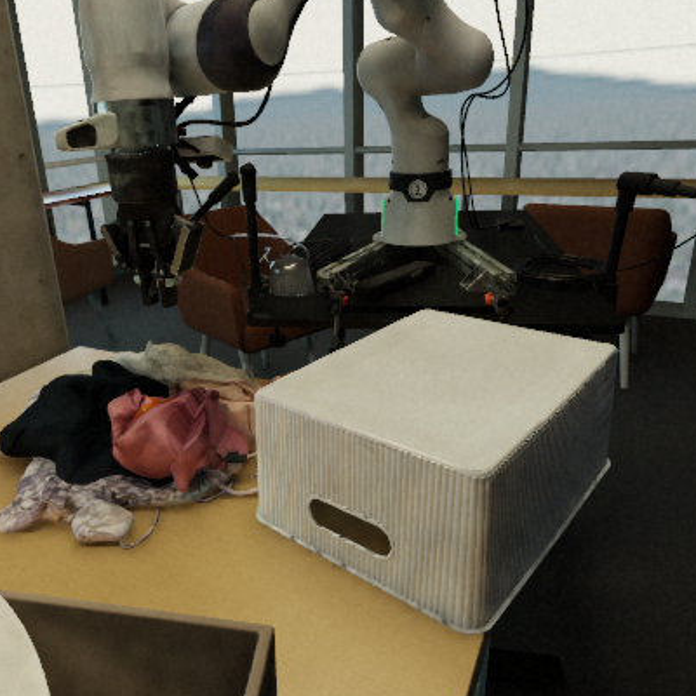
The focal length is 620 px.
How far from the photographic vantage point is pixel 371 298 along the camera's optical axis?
107.6cm

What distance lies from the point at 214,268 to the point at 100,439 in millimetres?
1949

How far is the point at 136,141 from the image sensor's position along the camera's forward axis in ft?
2.037

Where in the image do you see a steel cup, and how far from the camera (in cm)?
[293,279], 115.1 cm

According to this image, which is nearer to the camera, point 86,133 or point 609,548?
point 86,133

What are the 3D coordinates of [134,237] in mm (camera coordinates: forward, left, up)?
(685, 246, 127)

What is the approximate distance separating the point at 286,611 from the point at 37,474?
0.385m

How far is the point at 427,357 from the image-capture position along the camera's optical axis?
787 millimetres

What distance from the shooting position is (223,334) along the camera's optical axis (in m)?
2.322

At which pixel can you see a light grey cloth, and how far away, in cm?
(160,357), 86.2 cm

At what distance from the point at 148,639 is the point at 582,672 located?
144.9cm

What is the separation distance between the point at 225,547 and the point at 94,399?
11.17 inches

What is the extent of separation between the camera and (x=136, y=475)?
0.770 metres

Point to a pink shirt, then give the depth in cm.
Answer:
(145, 430), 70.5 cm

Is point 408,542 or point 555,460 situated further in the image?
point 555,460

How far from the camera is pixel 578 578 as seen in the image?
5.570 ft

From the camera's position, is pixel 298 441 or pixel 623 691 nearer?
pixel 298 441

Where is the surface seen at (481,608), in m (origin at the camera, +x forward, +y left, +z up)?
(0.575, -0.116, -0.232)

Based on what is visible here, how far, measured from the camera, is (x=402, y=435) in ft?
1.924

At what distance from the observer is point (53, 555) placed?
655 millimetres

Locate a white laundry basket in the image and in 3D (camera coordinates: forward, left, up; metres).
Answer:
[395, 416], at (0.633, -0.045, -0.069)
